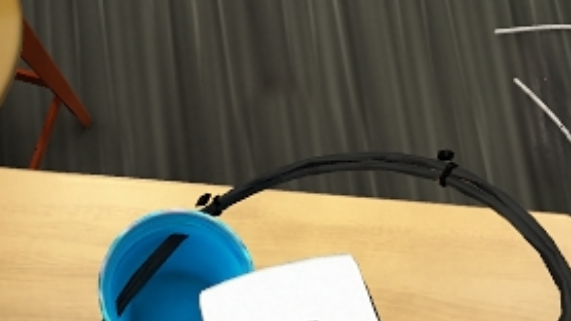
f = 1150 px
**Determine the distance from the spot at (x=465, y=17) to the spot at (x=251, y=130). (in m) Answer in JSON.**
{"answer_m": 0.42}

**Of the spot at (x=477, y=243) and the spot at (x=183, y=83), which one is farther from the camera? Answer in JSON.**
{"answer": "spot at (x=183, y=83)"}

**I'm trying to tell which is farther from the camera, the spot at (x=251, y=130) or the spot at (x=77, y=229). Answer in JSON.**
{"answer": "spot at (x=251, y=130)"}

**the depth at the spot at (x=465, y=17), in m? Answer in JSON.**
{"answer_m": 1.93}

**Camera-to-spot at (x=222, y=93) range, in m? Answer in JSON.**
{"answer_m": 1.85}

